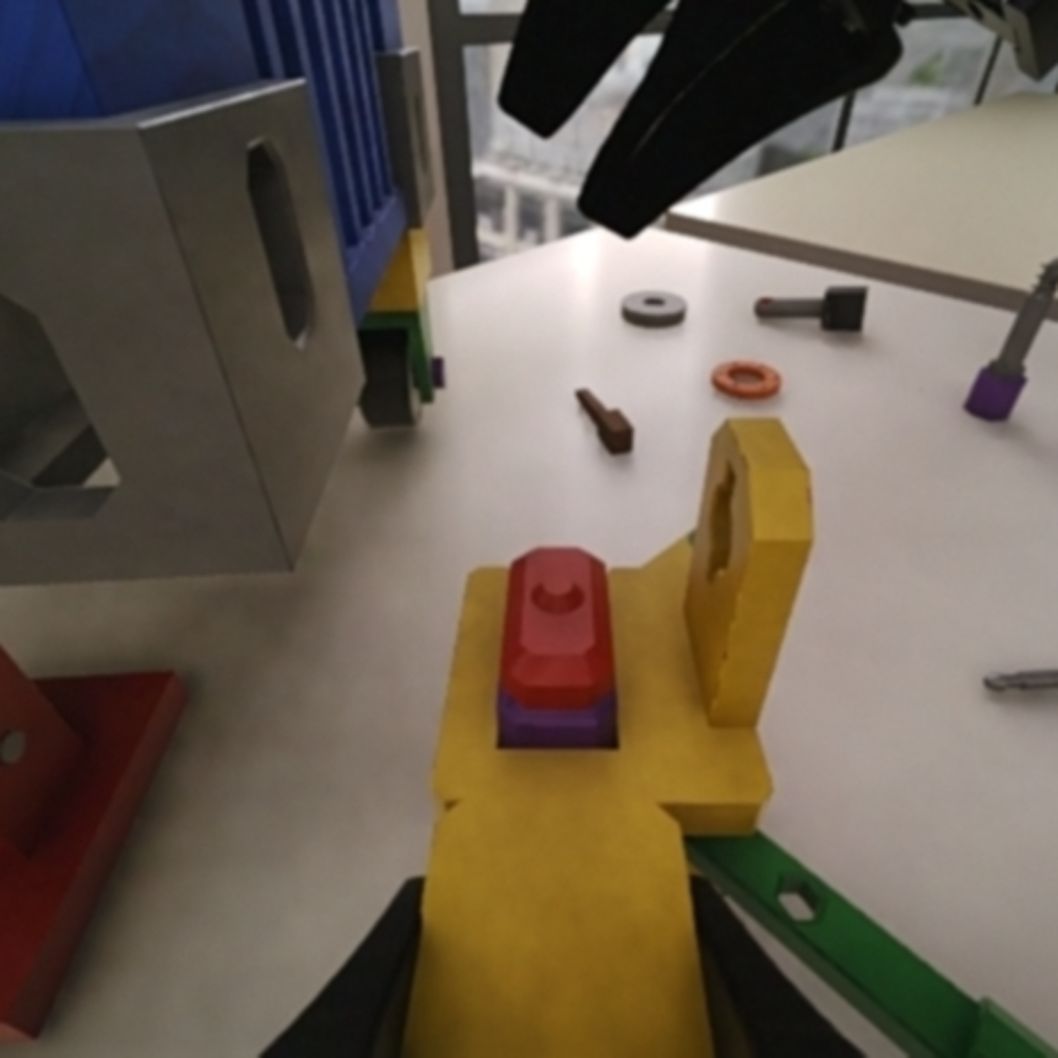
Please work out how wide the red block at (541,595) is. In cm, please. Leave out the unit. 2.1
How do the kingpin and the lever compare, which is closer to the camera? lever
